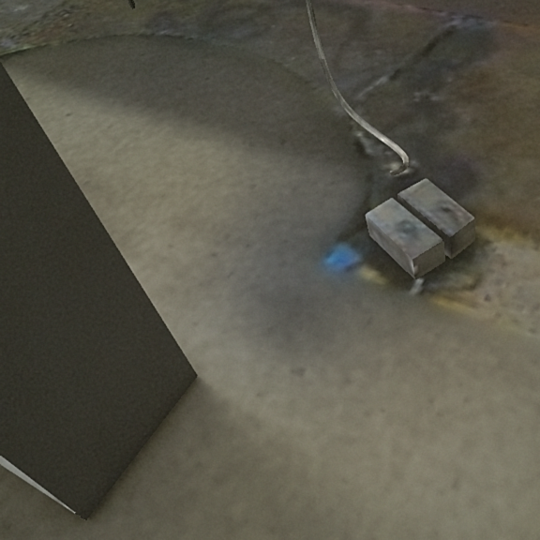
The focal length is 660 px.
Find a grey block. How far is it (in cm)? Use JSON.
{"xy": [402, 235], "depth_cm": 61.1}
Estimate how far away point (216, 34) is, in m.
0.95
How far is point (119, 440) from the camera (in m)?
0.51
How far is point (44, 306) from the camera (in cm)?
41.0
